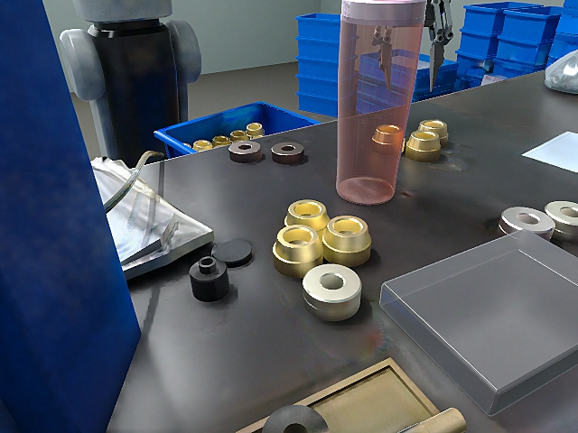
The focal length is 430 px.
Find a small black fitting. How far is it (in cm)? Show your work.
Pixel: (205, 271)
Endpoints: (205, 257), (213, 301)
Size in pixels = sqrt((213 - 205)^2 + (301 - 257)^2) = 45 px
True size: about 3.3 cm
Depth = focal length * true size / size in pixels = 430 * 3.3 / 45 = 31.5 cm
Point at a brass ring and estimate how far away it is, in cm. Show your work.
Pixel: (349, 252)
Endpoints: (322, 241), (371, 241)
Size in pixels = 371 - 322 = 49 px
True size: about 3.9 cm
Depth = focal length * true size / size in pixels = 430 * 3.9 / 49 = 34.2 cm
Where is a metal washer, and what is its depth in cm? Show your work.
Pixel: (244, 149)
Endpoints: (229, 153), (260, 150)
Size in pixels = sqrt((260 - 229)^2 + (153 - 150)^2) = 31 px
True size: about 3.8 cm
Depth = focal length * true size / size in pixels = 430 * 3.8 / 31 = 52.7 cm
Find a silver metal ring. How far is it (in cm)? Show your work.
Pixel: (336, 288)
Endpoints: (303, 292), (361, 292)
Size in pixels = 361 - 303 = 58 px
True size: about 3.9 cm
Depth = focal length * true size / size in pixels = 430 * 3.9 / 58 = 28.9 cm
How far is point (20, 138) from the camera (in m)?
0.16
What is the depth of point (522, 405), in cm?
23.7
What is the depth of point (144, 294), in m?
0.32
